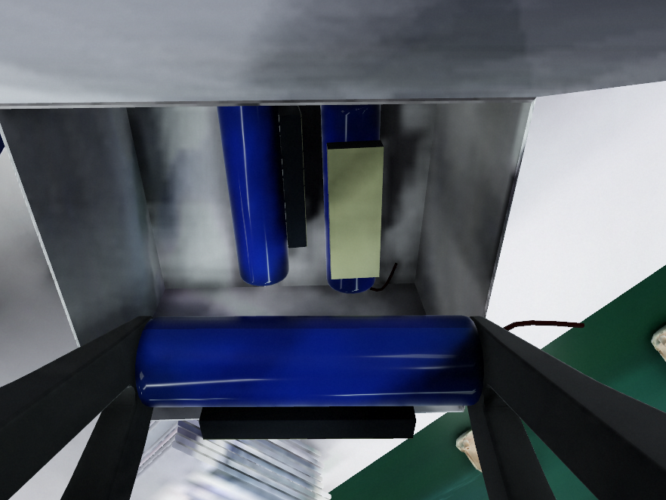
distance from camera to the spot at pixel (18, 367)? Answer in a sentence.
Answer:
The camera is 28.8 cm from the spot at pixel (18, 367).
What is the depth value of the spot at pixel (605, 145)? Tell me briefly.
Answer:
Around 23.5 cm.
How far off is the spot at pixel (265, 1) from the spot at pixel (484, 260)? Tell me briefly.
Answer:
Estimated: 10.4 cm.
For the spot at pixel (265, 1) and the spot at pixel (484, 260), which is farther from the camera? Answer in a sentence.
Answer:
My answer is the spot at pixel (484, 260).
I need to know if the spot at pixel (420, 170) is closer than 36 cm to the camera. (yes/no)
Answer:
yes
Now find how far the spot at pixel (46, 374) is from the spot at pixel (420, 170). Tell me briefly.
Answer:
Roughly 13.0 cm.
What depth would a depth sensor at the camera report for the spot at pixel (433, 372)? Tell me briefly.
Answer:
Roughly 8.8 cm.
